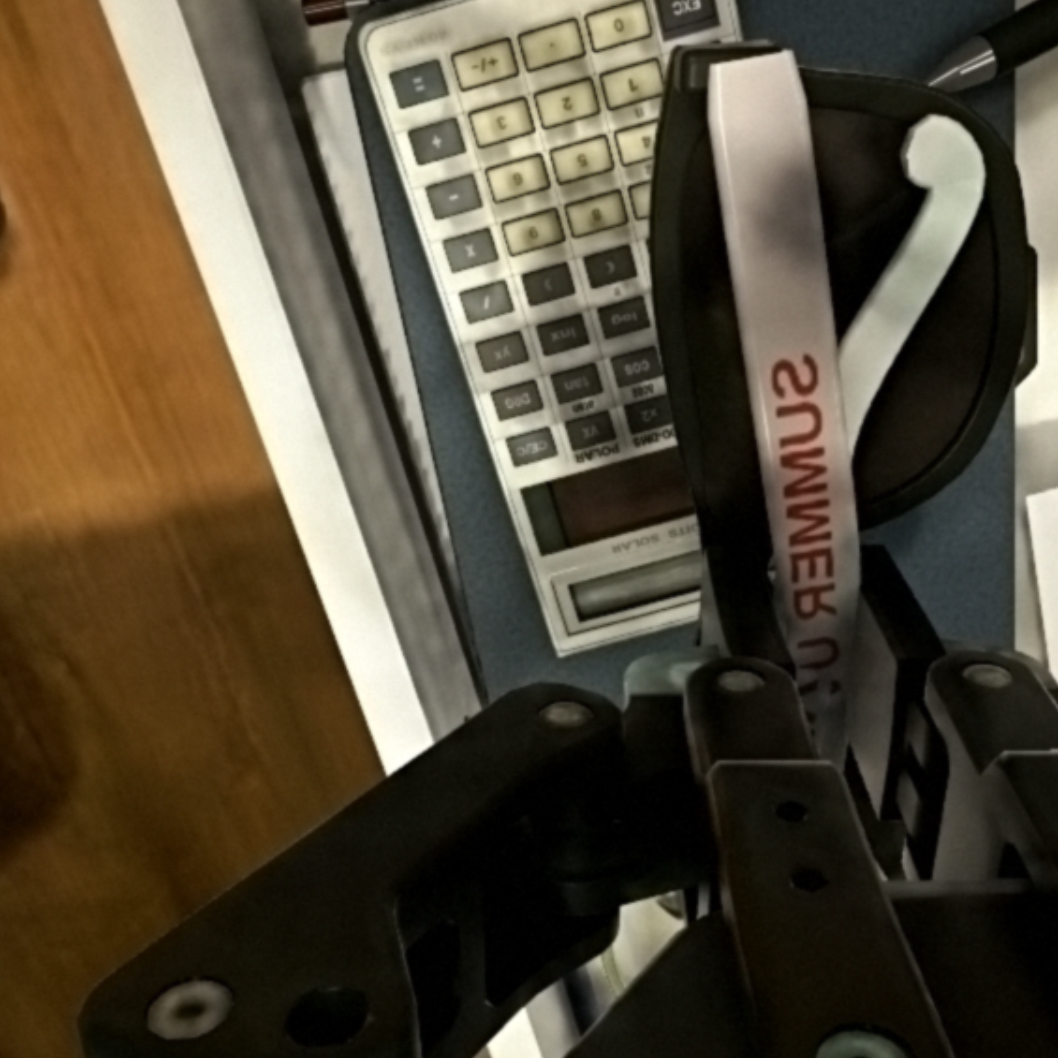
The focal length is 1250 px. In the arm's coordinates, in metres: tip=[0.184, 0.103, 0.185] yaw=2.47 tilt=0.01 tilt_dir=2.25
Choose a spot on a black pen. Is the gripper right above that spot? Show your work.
Black pen: at (980, 64)
Going straight down, the gripper lands at: (712, 401)
Offset right in the image: about 0.050 m
Offset up in the image: about 0.065 m
Image right, in the arm's axes = (cos(yaw), sin(yaw)) = (cos(2.47), sin(2.47)) = (-0.783, 0.622)
Image up, in the arm's axes = (-sin(yaw), cos(yaw)) = (-0.622, -0.783)
Move = offset right * image right + offset up * image up = 0.050 * (-0.783, 0.622) + 0.065 * (-0.622, -0.783) = (-0.080, -0.020) m
Target = tip + move = (0.184, 0.103) + (-0.080, -0.020) = (0.104, 0.083) m
Distance to move = sqrt((-0.080)^2 + (-0.020)^2) = 0.082 m
Lined up (within 0.02 m)? 0.082 >= 0.02, so no
